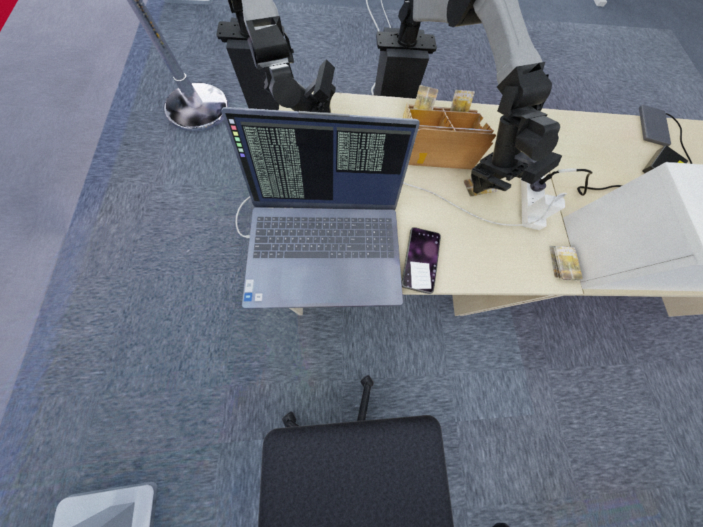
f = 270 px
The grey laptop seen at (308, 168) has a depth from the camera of 566 millimetres.
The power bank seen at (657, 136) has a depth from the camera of 800 millimetres.
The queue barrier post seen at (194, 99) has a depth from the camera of 1525 millimetres.
